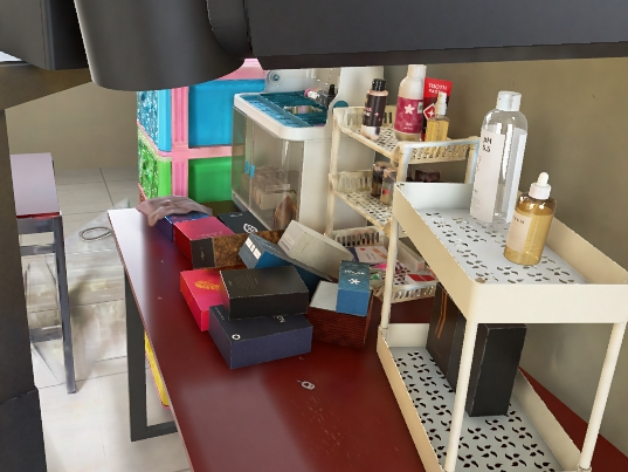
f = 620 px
(1) Depth of the dark grey box @ (234, 291) from the viewer?
A. 158 cm
B. 233 cm
C. 73 cm
D. 107 cm
Solution: D.
(2) Camera-to-amber dropper bottle @ (533, 214) range?
A. 82 cm
B. 177 cm
Solution: A.
(3) Please report the distance between the lens and point (599, 97).
A. 162 cm
B. 28 cm
C. 90 cm
D. 51 cm
Solution: C.
(4) For this image, determine the depth of the navy blue box @ (248, 339).
A. 203 cm
B. 102 cm
C. 144 cm
Solution: B.
(5) Estimate the distance that separates the amber dropper bottle @ (533, 214) and the black capped bottle @ (370, 130).
A. 46 cm
B. 25 cm
Solution: A.
(6) How much greater is the camera distance to point (185, 358) than to point (557, 50)?
A. 63 cm
B. 32 cm
Solution: A.
(7) What's the camera depth reading for the black capped bottle @ (370, 130)?
A. 120 cm
B. 234 cm
C. 62 cm
Solution: A.
(8) How far away from the viewer does point (520, 178) sit?
A. 195 cm
B. 106 cm
Solution: B.
